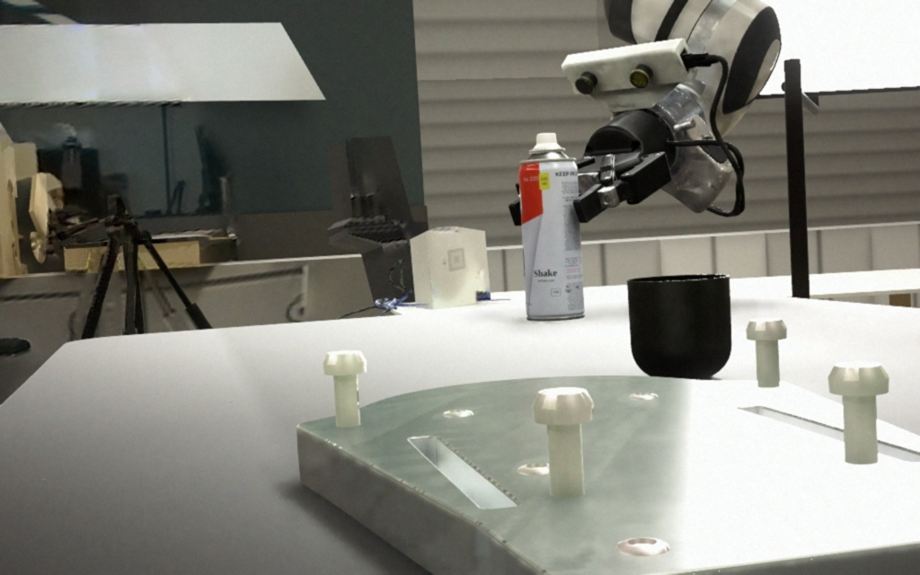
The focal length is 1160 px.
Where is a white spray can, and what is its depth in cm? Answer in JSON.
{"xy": [550, 298], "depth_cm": 102.1}
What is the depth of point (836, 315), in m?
0.923
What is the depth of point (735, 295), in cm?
121.6
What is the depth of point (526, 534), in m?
0.248
